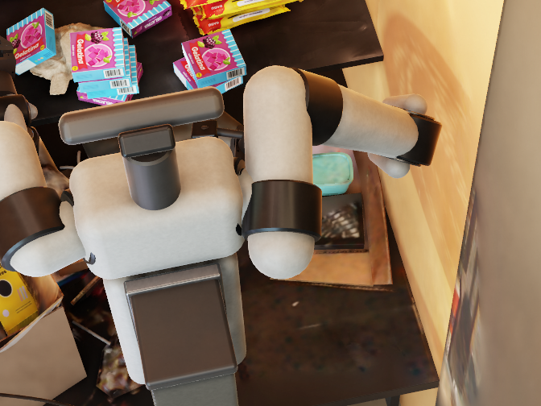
### In this image, which is closer: point column 317, row 402 or point column 187, row 396?
Point column 187, row 396

### How much is the distance from point column 187, row 396 to the purple box at pixel column 92, row 65?
0.77 m

### How far is point column 324, row 255 located from point column 512, row 69?
0.98 m

### Estimate depth: the purple box at pixel column 92, row 65.
2.10 m

### which is deeper point column 316, row 39 or point column 512, row 69
Point column 316, row 39

### Work out how much farther point column 324, row 255 lies from the camera than point column 199, row 208 does.
0.97 m

